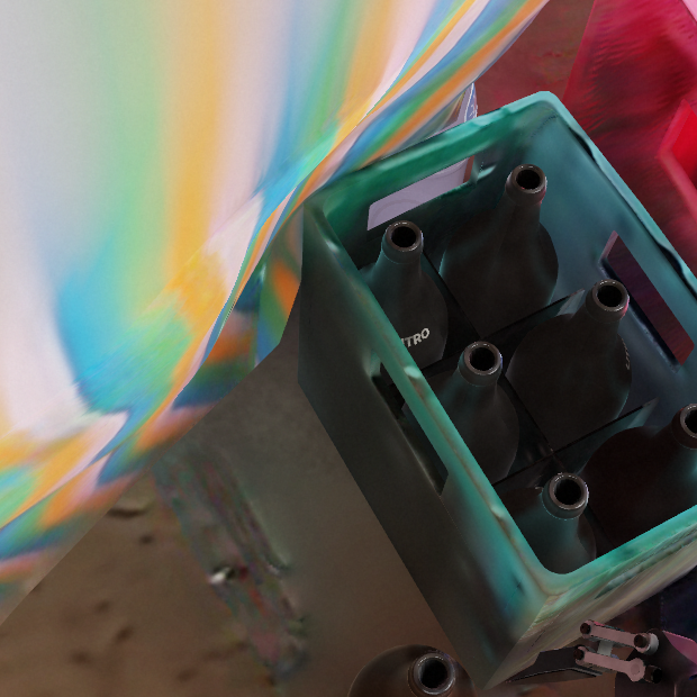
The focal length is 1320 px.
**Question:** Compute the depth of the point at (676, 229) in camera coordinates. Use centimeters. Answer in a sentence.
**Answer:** Relative to the camera, the point at (676, 229) sits at a depth of 104.7 centimeters.

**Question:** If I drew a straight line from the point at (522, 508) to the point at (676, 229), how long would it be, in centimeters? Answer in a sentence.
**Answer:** The point at (522, 508) and the point at (676, 229) are 29.6 centimeters apart.

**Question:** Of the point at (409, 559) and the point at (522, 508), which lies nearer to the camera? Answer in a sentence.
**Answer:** Weighing the point at (409, 559) against the point at (522, 508) for camera distance, the nearer is the point at (522, 508).

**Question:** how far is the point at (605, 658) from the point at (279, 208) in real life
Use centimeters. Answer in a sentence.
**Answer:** The point at (605, 658) lies at a distance from the point at (279, 208) of about 28.3 centimeters.

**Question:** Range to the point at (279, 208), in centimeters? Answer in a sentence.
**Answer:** Along the camera's viewing axis, the point at (279, 208) is 70.2 centimeters out.

